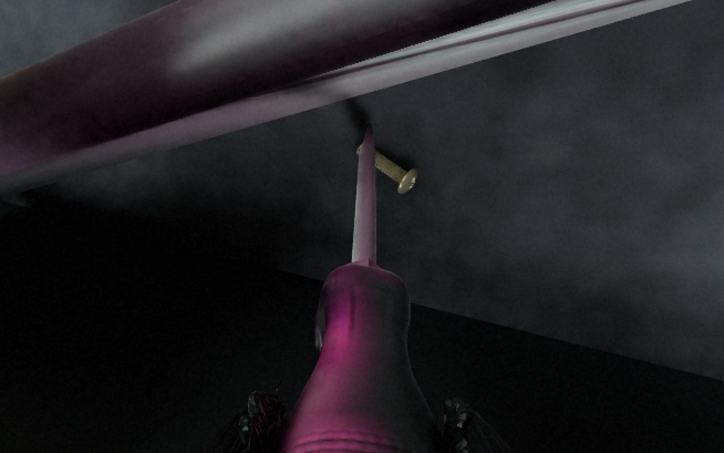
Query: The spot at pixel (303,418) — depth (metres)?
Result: Approximately 0.084m.
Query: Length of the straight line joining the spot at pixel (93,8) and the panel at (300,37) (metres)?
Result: Approximately 0.237m.
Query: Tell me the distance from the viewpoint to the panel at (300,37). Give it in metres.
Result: Approximately 0.113m.
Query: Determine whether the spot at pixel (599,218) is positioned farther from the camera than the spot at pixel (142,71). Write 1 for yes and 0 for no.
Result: 1
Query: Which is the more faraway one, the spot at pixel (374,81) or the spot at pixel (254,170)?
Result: The spot at pixel (254,170).
